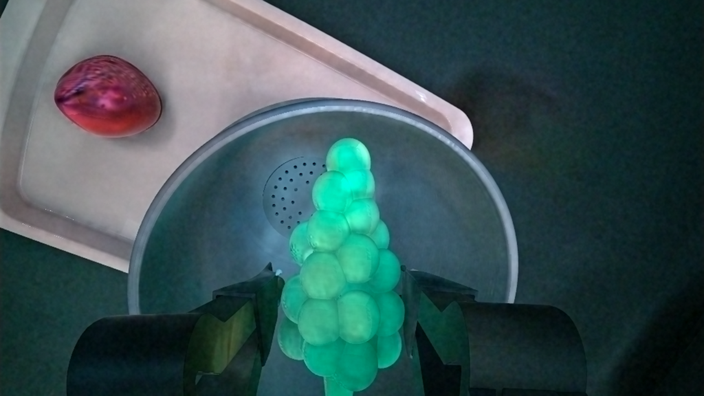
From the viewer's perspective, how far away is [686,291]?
320mm

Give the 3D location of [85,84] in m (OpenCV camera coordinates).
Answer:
(-0.104, -0.045, 0.184)

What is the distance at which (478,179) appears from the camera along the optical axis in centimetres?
14.8

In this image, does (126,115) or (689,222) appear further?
(689,222)

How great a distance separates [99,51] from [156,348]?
185 mm

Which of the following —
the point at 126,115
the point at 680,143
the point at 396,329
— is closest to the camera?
the point at 396,329

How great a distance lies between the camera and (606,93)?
267 millimetres

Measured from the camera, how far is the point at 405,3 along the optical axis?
0.234 m

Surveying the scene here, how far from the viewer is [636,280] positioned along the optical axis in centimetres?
31.0

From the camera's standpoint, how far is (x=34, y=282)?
24.5cm

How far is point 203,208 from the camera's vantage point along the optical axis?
21.2cm

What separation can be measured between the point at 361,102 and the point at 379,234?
4.1 centimetres

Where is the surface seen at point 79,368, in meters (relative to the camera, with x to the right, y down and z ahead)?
(-0.045, 0.028, 0.078)

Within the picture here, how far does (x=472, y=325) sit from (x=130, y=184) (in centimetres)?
20.6

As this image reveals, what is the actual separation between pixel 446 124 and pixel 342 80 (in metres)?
0.059

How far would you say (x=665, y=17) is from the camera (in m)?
0.259

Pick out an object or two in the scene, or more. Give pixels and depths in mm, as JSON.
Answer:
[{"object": "green grapes", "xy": [333, 288], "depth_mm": 135}, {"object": "red fruit", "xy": [102, 89], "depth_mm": 187}]

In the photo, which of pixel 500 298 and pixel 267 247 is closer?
pixel 500 298
